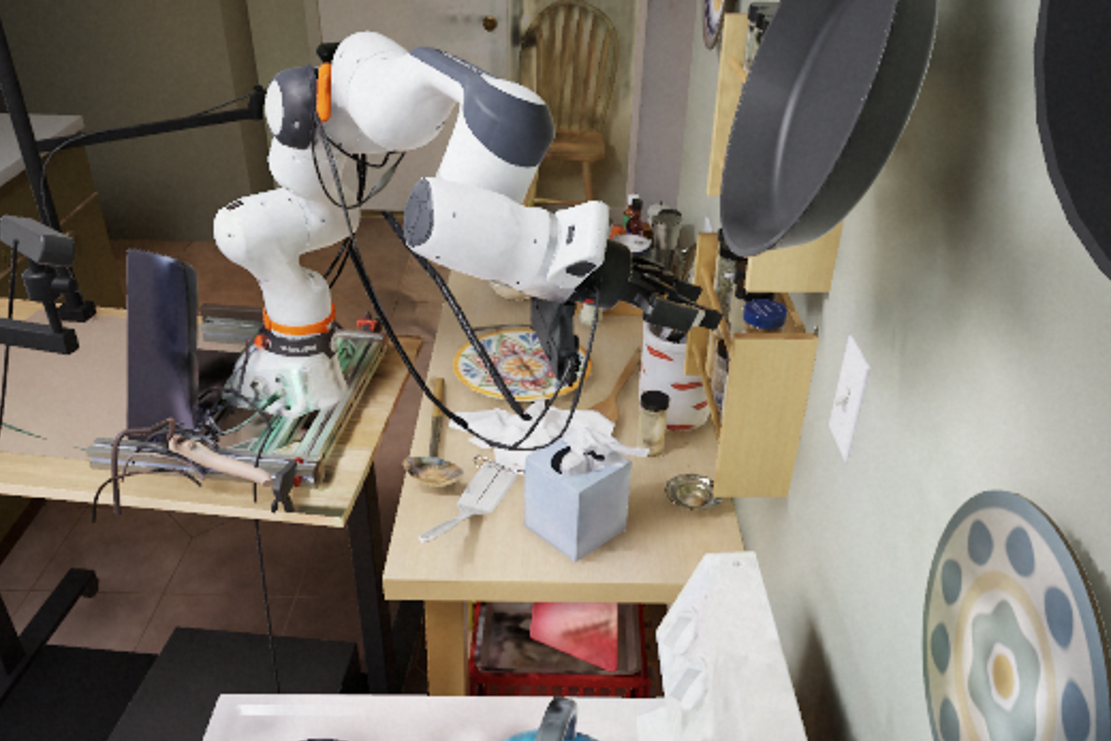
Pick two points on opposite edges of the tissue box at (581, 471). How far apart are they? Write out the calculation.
Physical span ~ 19.0 cm
Endpoints: (558, 550), (595, 429)
Span in pixels = sqrt((595 - 558)**2 + (550 - 429)**2) = 127 px
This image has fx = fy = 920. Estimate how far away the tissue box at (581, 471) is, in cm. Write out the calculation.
Depth = focal length * physical span / span in pixels = 920 * 19.0 / 127 = 137.6 cm
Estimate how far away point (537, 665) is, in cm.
176.0
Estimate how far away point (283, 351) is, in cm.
162.6
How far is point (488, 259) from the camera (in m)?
0.913
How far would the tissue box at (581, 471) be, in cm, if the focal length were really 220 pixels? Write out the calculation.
Depth = focal length * physical span / span in pixels = 220 * 19.0 / 127 = 32.9 cm
